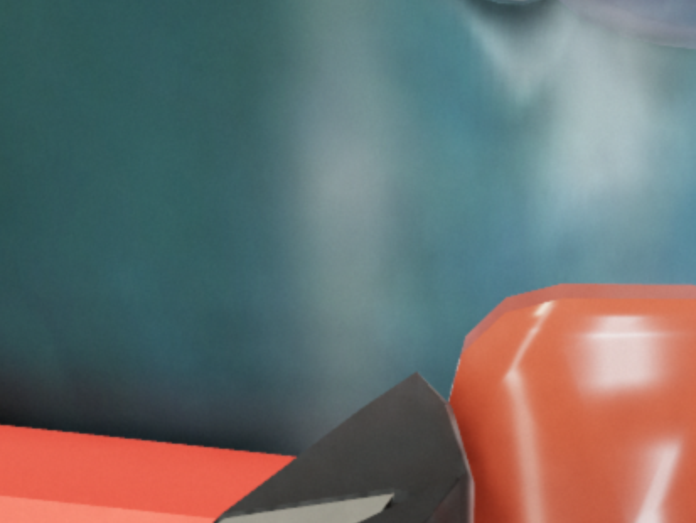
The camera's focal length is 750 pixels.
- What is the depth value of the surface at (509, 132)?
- Approximately 12.7 centimetres
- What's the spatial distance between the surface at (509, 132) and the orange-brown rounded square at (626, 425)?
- Approximately 7.5 centimetres
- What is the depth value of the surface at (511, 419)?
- Approximately 6.4 centimetres
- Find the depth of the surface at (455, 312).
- Approximately 13.6 centimetres
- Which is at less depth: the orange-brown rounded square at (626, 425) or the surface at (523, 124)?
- The orange-brown rounded square at (626, 425)
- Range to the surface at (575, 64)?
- Approximately 12.2 centimetres
